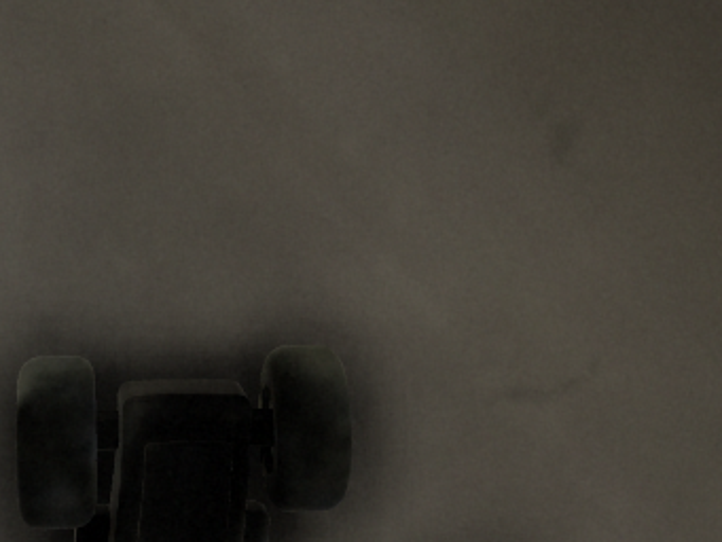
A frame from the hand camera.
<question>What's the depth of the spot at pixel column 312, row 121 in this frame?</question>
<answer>11.9 cm</answer>
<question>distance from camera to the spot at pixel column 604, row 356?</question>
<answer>12.7 cm</answer>
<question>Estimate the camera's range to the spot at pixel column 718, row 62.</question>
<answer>12.6 cm</answer>
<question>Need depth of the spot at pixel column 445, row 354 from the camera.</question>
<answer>12.5 cm</answer>
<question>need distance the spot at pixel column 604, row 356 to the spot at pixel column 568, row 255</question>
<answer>1.0 cm</answer>
